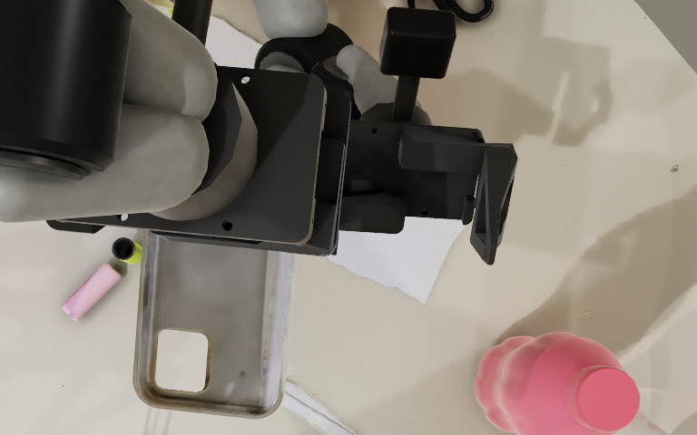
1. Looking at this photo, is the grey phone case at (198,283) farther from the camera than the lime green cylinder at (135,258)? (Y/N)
N.
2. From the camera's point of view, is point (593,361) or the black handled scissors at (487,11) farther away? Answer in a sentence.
It would be the black handled scissors at (487,11).
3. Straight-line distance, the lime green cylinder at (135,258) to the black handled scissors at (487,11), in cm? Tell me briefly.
About 35.0 cm.
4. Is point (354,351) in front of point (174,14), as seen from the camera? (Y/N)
N.
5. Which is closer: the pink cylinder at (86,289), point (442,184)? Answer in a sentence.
That's point (442,184).
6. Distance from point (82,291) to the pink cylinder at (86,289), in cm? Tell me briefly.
Straight line: 0.4 cm.
